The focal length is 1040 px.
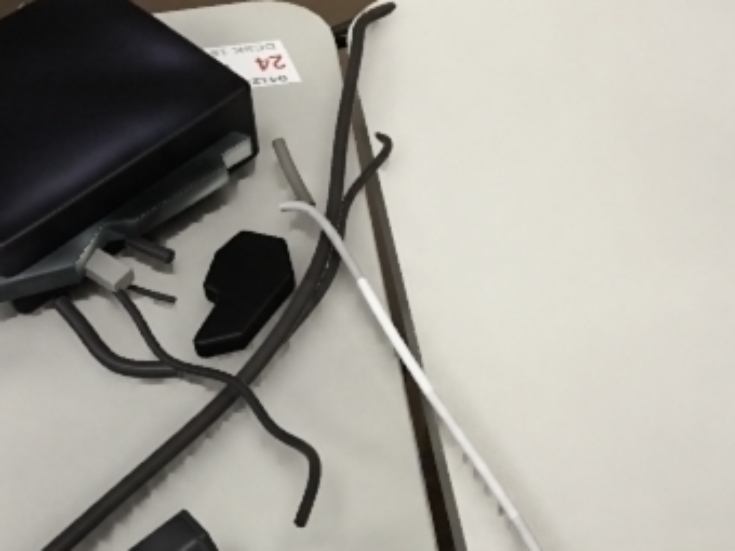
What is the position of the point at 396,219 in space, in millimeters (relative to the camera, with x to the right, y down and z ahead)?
(11, -21, 385)

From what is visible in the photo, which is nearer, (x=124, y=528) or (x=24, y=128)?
(x=124, y=528)

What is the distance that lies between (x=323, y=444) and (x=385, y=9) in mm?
218

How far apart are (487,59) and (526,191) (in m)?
0.078

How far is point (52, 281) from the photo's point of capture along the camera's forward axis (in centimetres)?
34.7

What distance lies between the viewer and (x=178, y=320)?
1.171 feet

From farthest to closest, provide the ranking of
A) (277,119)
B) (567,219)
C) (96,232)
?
(277,119) > (567,219) > (96,232)

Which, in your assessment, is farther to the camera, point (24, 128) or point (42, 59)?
point (42, 59)

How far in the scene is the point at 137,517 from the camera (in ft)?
1.020

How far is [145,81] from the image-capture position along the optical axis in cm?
38.1

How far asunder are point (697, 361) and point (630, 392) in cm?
2.6

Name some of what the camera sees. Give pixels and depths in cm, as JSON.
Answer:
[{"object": "black flat box", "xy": [141, 109], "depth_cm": 37.1}]

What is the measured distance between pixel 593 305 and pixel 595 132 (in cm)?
8.6

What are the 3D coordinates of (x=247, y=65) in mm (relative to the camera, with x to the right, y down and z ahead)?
(-52, -90, 443)

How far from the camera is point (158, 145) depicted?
0.359 m

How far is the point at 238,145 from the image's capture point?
0.381 metres

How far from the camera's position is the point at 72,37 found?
39.9 cm

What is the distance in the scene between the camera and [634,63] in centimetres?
43.7
